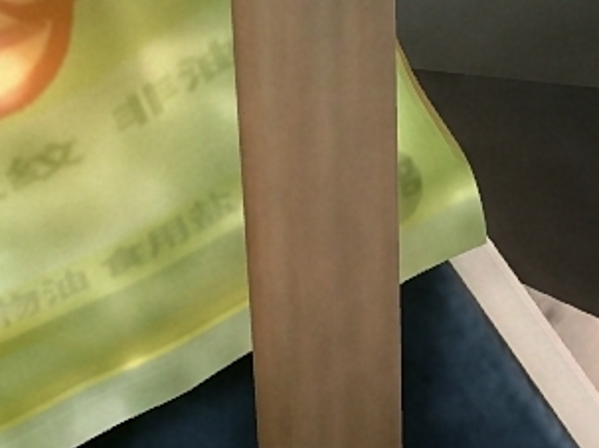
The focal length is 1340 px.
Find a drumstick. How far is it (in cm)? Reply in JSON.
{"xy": [348, 70], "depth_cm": 12.3}
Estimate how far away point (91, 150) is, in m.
0.130
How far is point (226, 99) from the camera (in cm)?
13.6
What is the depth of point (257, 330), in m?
0.137
